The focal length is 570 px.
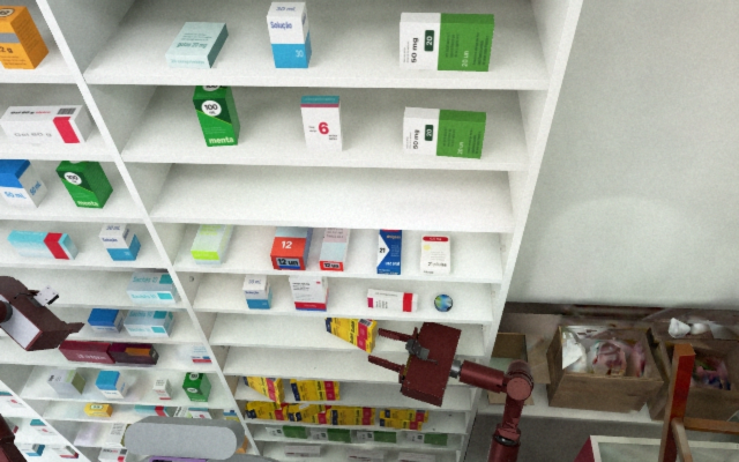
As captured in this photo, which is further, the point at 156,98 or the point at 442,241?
the point at 442,241

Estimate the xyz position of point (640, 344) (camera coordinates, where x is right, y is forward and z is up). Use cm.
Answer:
(68.3, 143.2, -28.7)

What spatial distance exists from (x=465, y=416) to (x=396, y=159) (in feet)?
3.30

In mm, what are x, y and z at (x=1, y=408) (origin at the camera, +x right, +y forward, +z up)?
(-1141, 1761, -550)

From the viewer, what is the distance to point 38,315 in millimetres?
1015

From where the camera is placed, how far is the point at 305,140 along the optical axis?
90.2cm

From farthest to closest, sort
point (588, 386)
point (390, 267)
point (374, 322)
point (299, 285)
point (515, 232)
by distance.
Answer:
point (588, 386) → point (374, 322) → point (299, 285) → point (390, 267) → point (515, 232)

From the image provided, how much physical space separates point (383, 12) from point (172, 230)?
1.872 ft

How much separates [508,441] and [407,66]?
32.14 inches

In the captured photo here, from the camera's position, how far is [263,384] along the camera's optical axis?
1.49 metres

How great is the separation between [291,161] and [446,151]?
238 mm

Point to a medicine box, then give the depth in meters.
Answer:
(22, 246), 1.116 meters

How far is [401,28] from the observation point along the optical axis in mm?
724

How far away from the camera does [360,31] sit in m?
0.84

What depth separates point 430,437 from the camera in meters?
1.68

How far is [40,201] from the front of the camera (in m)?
1.03

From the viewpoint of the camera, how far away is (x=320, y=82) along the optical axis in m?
0.77

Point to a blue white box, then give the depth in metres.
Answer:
(107,382), 1.557 metres

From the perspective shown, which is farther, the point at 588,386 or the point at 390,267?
the point at 588,386
